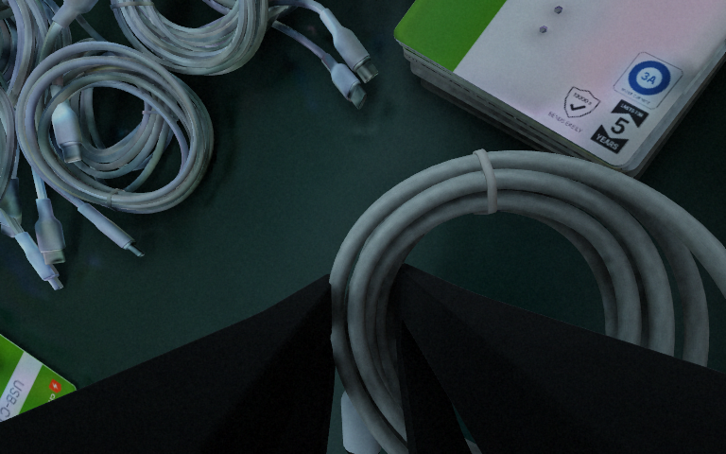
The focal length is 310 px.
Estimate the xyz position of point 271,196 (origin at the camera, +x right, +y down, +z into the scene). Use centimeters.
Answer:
(-4.7, -1.6, 15.8)

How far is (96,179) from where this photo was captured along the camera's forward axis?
17.8cm

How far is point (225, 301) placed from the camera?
15.7 cm

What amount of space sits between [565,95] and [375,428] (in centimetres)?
12.4

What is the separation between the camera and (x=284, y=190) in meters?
0.16

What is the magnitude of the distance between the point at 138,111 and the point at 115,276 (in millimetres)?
97

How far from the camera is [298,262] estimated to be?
0.496ft

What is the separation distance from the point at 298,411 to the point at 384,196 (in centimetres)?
4.3

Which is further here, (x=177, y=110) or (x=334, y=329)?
(x=177, y=110)

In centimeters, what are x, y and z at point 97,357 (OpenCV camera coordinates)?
(-14.7, 7.2, 17.0)

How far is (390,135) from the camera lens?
0.15 meters

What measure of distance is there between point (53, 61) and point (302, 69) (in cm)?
11.1

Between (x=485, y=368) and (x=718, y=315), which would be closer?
(x=485, y=368)

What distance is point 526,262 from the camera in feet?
0.43

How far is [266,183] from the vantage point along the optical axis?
159 millimetres

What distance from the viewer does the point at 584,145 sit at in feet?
0.35

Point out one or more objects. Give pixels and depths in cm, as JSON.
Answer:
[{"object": "white coil", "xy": [75, 189], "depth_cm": 15.1}, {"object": "white coiled cable", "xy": [640, 283], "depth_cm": 6.5}]
